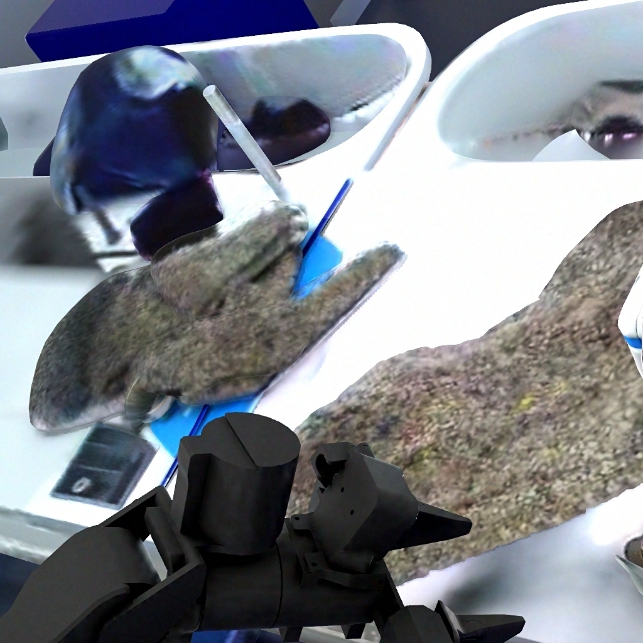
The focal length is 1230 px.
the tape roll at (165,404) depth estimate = 1.33 m
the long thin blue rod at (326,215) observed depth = 1.44 m
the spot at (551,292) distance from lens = 1.18 m
